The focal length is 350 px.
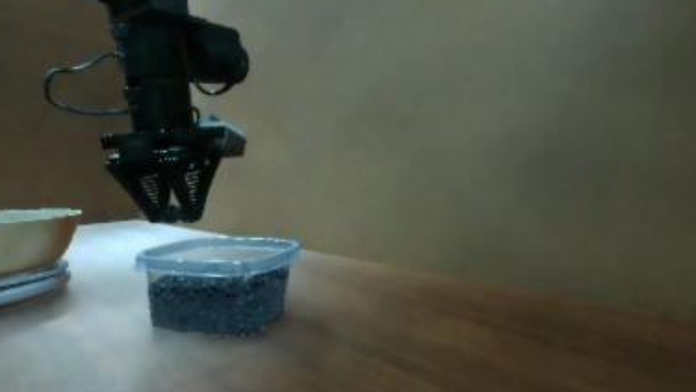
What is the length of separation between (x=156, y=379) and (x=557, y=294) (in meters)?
0.440

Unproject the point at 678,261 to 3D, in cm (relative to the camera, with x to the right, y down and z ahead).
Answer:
(37.4, 7.0, 35.5)

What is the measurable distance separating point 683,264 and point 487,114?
0.961ft

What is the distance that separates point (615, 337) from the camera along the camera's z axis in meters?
0.328

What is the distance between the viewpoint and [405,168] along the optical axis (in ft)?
1.945

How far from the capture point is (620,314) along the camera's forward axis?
1.225 feet

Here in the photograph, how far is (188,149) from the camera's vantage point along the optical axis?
1.219 ft

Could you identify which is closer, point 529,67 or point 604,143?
point 604,143

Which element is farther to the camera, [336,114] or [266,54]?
[266,54]

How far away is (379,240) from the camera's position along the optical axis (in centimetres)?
63.9

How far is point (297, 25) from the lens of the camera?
77.0cm

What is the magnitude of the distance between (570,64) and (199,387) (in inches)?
20.71

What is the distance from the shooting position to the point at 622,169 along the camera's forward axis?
380 mm

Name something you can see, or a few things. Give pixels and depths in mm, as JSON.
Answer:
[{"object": "clear plastic container", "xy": [214, 257], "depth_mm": 485}]

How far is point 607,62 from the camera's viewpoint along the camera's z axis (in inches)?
14.80

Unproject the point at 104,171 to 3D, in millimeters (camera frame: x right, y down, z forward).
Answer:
(-765, -107, 1247)

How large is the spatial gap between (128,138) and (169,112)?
45mm

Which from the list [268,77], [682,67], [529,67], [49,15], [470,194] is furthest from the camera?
[49,15]
